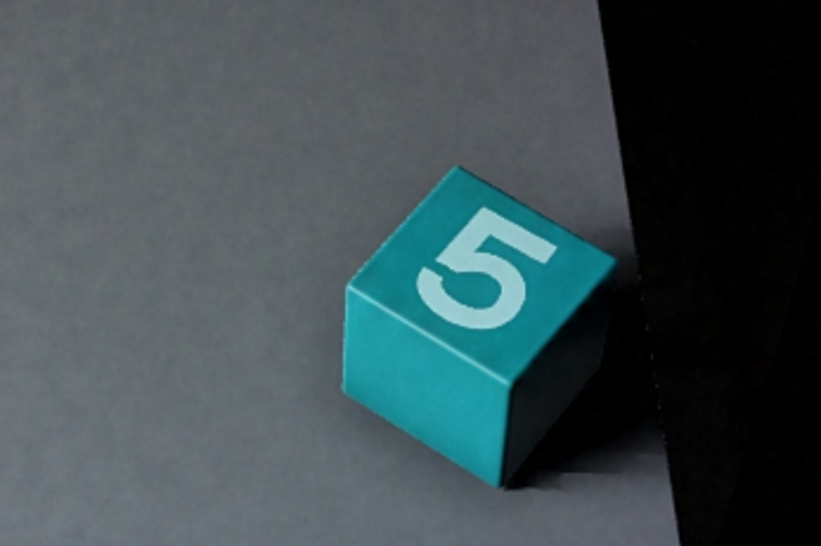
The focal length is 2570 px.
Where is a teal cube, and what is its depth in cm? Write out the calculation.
Pixel: (467, 313)
Endpoints: (406, 432), (542, 215)
Span in the image = √((542 - 406)² + (432 - 215)²) = 256 px
Physical span ≈ 4.0 cm
Distance from the camera = focal length · physical span / span in the image = 2570 · 4.0 / 256 = 40.2 cm
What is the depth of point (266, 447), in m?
0.40
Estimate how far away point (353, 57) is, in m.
0.44
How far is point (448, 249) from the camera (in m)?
0.38
